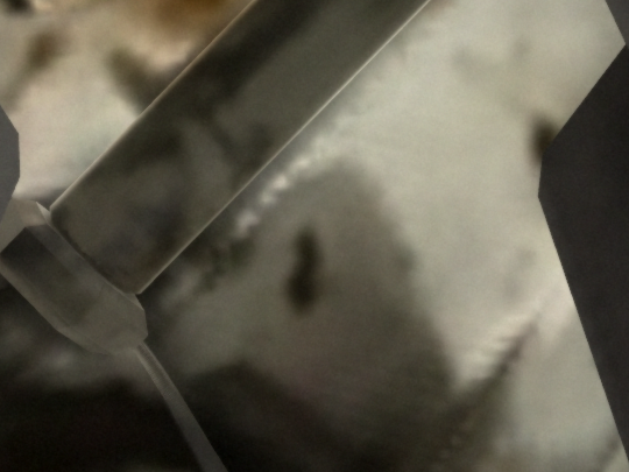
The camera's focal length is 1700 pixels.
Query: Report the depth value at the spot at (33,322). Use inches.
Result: 5.0
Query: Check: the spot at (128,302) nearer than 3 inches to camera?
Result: No
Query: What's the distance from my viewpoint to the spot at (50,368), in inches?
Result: 4.9
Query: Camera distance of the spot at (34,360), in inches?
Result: 4.9
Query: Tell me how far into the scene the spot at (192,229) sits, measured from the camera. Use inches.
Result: 4.9
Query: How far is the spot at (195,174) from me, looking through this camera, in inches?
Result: 4.8
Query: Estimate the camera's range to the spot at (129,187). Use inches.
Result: 4.8
